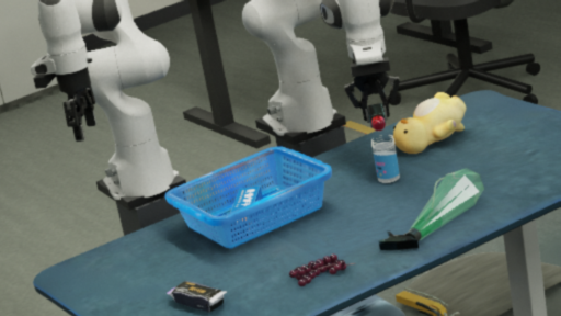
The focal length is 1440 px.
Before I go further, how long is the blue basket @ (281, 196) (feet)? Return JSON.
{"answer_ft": 1.2}
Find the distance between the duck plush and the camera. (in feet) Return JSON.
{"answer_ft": 11.9}
